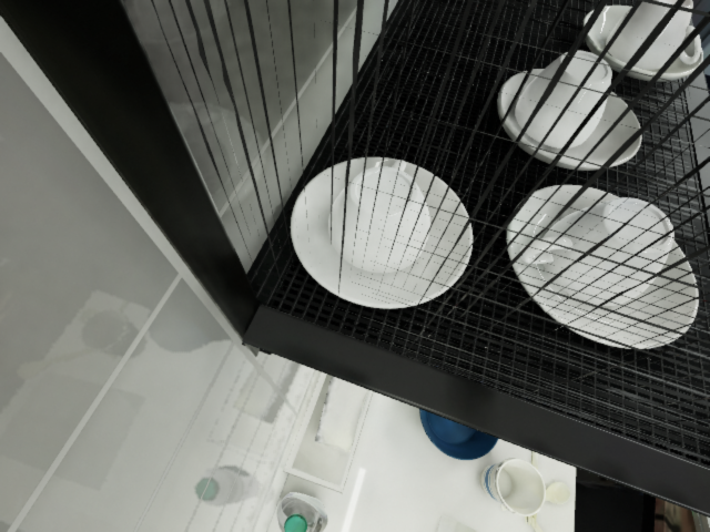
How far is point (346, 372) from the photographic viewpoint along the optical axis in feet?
0.659

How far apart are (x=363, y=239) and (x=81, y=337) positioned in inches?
5.24

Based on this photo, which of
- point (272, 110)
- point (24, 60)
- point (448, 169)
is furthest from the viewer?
point (448, 169)

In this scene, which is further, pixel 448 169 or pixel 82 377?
pixel 448 169

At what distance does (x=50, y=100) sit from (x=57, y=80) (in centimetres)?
2.4

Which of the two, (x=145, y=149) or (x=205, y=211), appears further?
(x=205, y=211)

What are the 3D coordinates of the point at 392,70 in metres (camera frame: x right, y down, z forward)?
(0.035, -0.187, 0.340)

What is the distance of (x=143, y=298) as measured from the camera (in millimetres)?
142

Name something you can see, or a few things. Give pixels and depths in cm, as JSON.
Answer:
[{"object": "paper cup", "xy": [525, 488], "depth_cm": 69.5}]

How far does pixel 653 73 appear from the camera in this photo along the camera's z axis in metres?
0.328

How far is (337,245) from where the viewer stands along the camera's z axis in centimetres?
22.0

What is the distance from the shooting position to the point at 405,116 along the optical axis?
1.016ft

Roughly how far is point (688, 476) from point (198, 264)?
0.866 ft

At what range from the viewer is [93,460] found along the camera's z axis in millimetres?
144

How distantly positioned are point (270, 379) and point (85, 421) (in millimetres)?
269

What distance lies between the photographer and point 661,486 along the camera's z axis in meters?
0.184

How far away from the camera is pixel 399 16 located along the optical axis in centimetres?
38.7

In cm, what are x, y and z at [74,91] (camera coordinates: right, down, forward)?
(-5.6, -3.5, 7.1)
